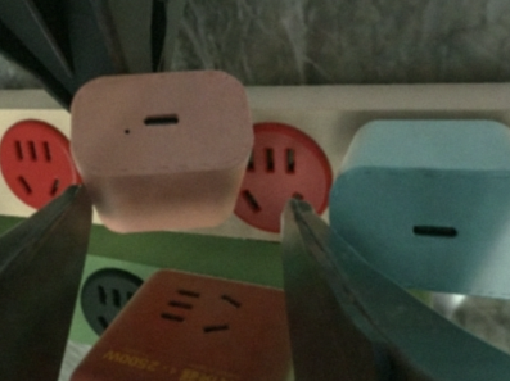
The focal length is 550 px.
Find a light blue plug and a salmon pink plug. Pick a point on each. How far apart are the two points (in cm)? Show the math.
Light blue plug: pixel (420, 226), depth ≈ 11.4 cm
Salmon pink plug: pixel (172, 137), depth ≈ 12.7 cm
Offset across the image ≈ 5.6 cm
Depth offset = 12.7 − 11.4 = 1.3 cm
Distance = √(offset across the image² + depth offset²) = √(5.6² + 1.3²) = 5.7 cm
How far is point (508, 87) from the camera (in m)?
0.159
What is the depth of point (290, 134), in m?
0.162
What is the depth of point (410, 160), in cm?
11.4
